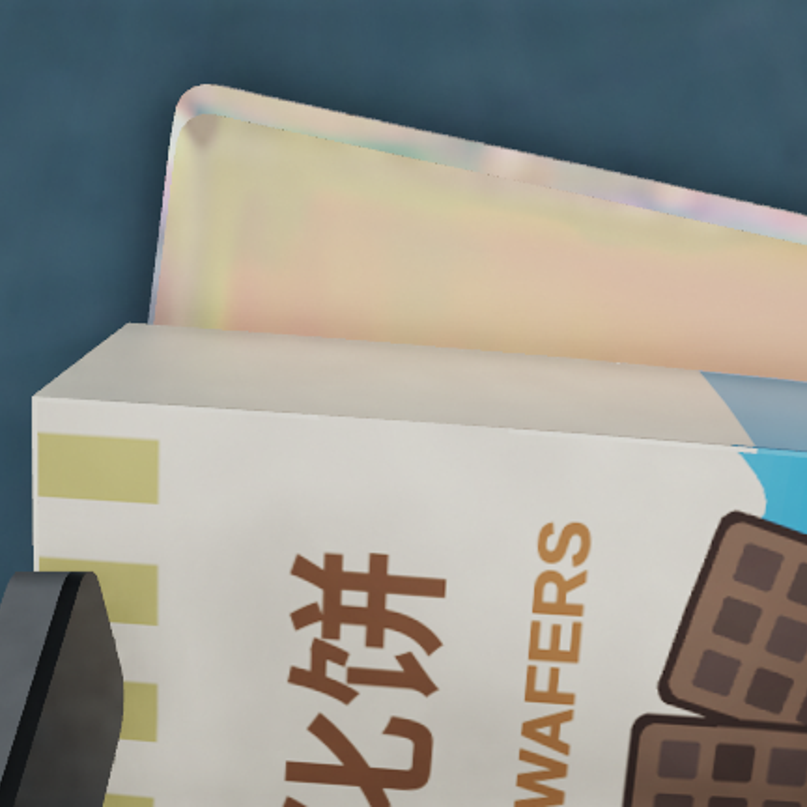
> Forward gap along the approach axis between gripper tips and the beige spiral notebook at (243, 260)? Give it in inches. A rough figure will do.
Approx. 3 inches.
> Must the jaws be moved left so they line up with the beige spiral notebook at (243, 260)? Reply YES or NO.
YES.
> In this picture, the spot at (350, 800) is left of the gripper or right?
Left.
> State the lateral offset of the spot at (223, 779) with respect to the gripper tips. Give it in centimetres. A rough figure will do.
Left 4 centimetres.
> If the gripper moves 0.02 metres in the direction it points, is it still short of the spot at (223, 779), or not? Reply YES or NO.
NO.
